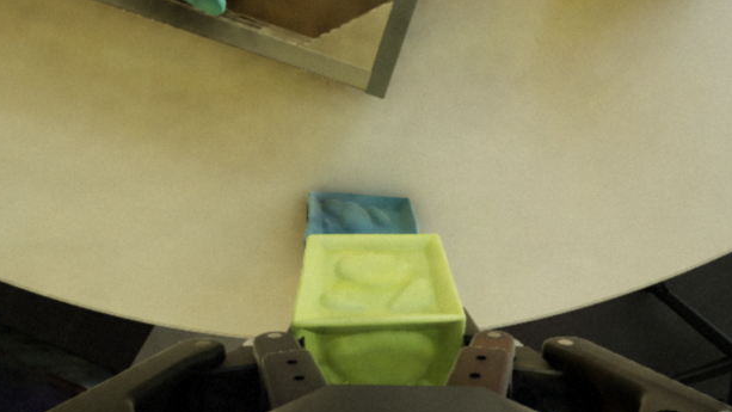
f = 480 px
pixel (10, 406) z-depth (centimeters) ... 36.5
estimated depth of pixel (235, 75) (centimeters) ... 24.4
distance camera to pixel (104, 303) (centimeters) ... 29.5
